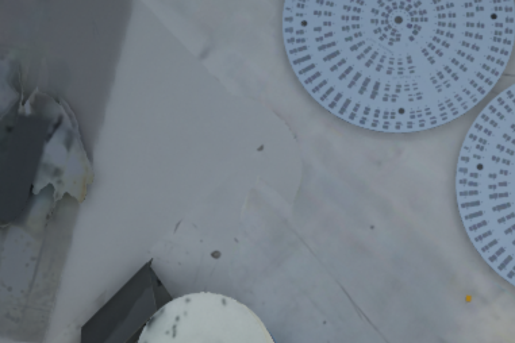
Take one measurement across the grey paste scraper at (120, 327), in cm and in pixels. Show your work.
Physical size ≈ 2.6 cm
Endpoints: (100, 308), (135, 342)
Size in pixels = sqrt((135 - 100)^2 + (342 - 308)^2) = 49 px
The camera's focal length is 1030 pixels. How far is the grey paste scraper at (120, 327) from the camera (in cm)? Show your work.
Distance = focal length * physical size / size in pixels = 1030 * 2.6 / 49 = 54.7 cm
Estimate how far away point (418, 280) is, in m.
0.539
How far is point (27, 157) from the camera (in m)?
0.559
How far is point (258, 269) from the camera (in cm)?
54.4
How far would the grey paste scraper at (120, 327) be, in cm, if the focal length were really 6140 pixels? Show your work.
Distance = focal length * physical size / size in pixels = 6140 * 2.6 / 49 = 325.8 cm
